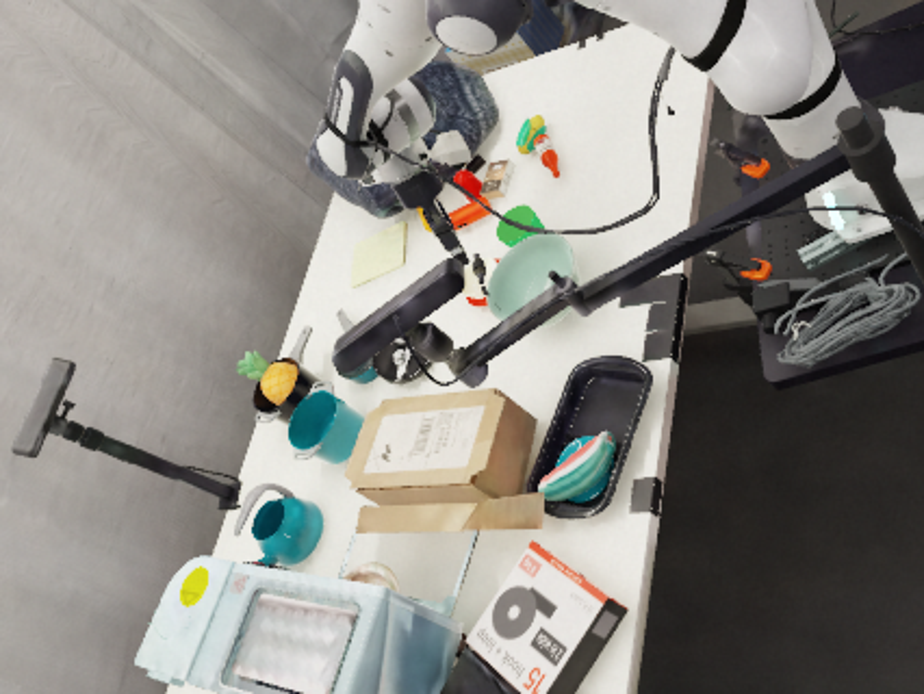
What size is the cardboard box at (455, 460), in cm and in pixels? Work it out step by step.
Actual span: about 28.9 cm
Edge pixels: (347, 465), (529, 457)
Span in pixels = sqrt((529 - 347)^2 + (465 - 457)^2) = 182 px
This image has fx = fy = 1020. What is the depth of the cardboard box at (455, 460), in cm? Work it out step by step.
Depth = focal length * actual span / span in pixels = 1020 * 28.9 / 182 = 162.0 cm
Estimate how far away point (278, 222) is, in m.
2.432
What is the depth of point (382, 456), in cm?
156.2
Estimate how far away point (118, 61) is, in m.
2.124
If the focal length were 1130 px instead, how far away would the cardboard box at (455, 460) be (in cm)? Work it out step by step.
Depth = focal length * actual span / span in pixels = 1130 * 28.9 / 182 = 179.4 cm
